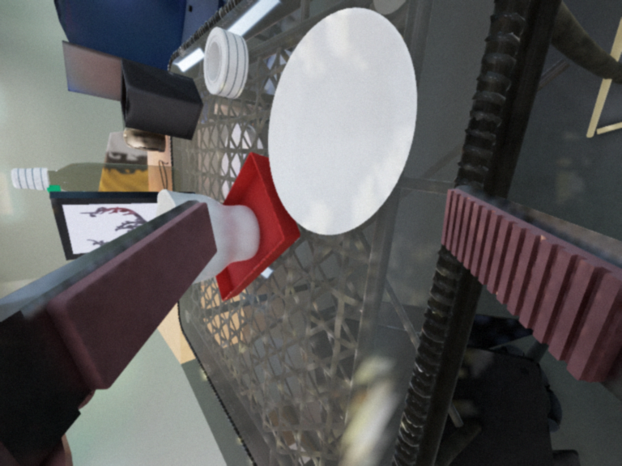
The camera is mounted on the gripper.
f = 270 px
Laterally, the dark grey open box at <147, 87> lies away from the gripper tips by 25.3 cm left.
The gripper is lined up with the white plate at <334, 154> once it moves 1.0 cm right and 0.8 cm up.
The gripper's remaining advance to be level with the white plate is 11.5 cm.
Your fingertips get to the white tape roll if you move the hand 10.3 cm left, 8.1 cm up and 23.9 cm forward.
The side of the gripper that point <293, 112> is on is the left.
